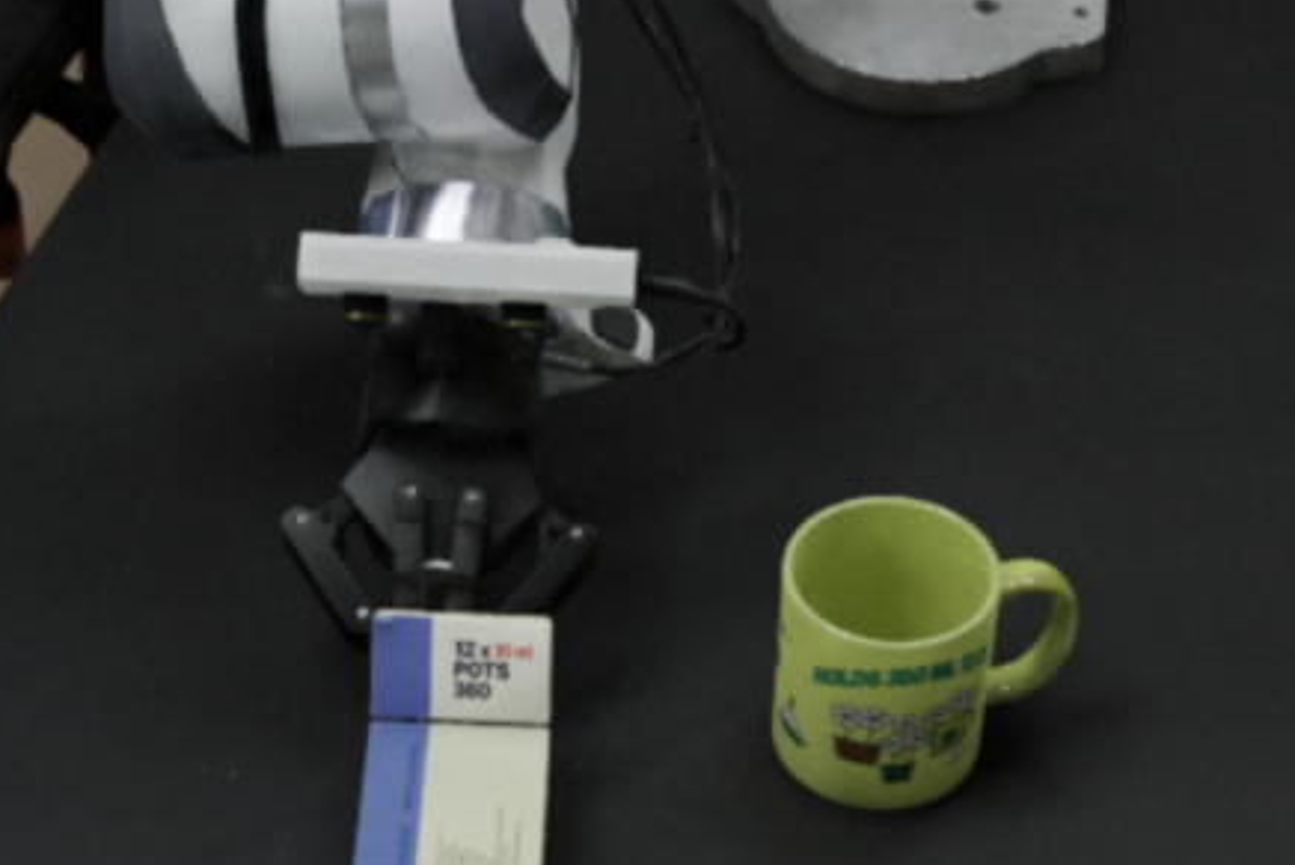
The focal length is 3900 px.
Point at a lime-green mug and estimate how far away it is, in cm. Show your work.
Position in the image: (847, 584)
Edge pixels: (820, 796), (969, 523)
Span in the image = √((969 − 820)² + (796 − 523)²) = 311 px
Physical span ≈ 12.5 cm
Depth = focal length × physical span ÷ span in the image = 3900 × 12.5 ÷ 311 = 156.8 cm
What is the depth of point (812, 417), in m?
1.738
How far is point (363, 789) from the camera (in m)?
1.527
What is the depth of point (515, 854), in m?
1.501
